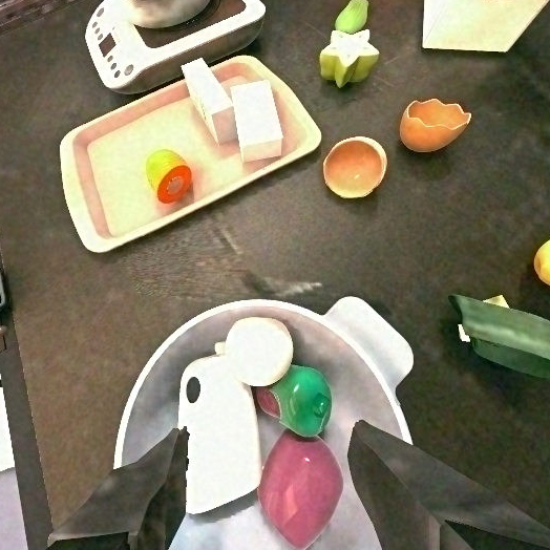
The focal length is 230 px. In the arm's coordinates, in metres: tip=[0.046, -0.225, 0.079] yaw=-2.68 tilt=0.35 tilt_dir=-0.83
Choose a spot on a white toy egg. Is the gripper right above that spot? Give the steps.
White toy egg: at (257, 351)
Spot straight below the gripper: (270, 392)
Gap right in the picture ≈ -0.006 m
Gap up in the picture ≈ 0.022 m
Picture right, in the arm's axes = (cos(yaw), sin(yaw)) = (cos(-2.68), sin(-2.68)) = (-0.895, -0.445)
Picture up, in the arm's axes = (-sin(yaw), cos(yaw)) = (0.445, -0.895)
Move = gap right × picture right + gap up × picture up = -0.006 × (-0.895, -0.445) + 0.022 × (0.445, -0.895) = (0.015, -0.017) m
New position = tip + move = (0.046, -0.225) + (0.015, -0.017) = (0.061, -0.242) m
Distance to move = √(0.015² + (-0.017)²) = 0.023 m
Lined up (within 0.02 m)? 0.023 ≥ 0.02, so no
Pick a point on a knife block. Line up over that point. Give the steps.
Knife block: at (447, 24)
Spot straight below the gripper: (270, 392)
Gap right in the picture ≈ 0.174 m
Gap up in the picture ≈ 0.299 m
Picture right, in the arm's axes = (cos(yaw), sin(yaw)) = (cos(-2.68), sin(-2.68)) = (-0.895, -0.445)
Picture up, in the arm's axes = (-sin(yaw), cos(yaw)) = (0.445, -0.895)
Move = gap right × picture right + gap up × picture up = 0.174 × (-0.895, -0.445) + 0.299 × (0.445, -0.895) = (-0.023, -0.345) m
New position = tip + move = (0.046, -0.225) + (-0.023, -0.345) = (0.023, -0.570) m
Distance to move = √((-0.023)² + (-0.345)²) = 0.346 m
Lined up to begin with (within 0.02 m)? 0.346 ≥ 0.02, so no
